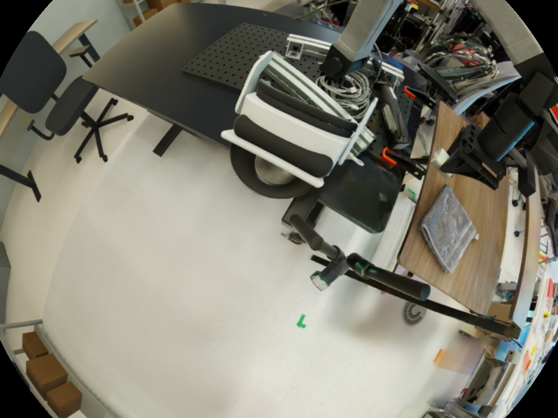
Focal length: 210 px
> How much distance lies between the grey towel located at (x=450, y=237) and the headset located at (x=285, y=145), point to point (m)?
Approx. 0.455 metres.
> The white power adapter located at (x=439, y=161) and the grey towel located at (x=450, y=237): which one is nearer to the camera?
The white power adapter.
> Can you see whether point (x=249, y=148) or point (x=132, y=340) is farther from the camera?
Point (x=132, y=340).
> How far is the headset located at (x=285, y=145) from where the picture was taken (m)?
Approx. 0.301 metres.
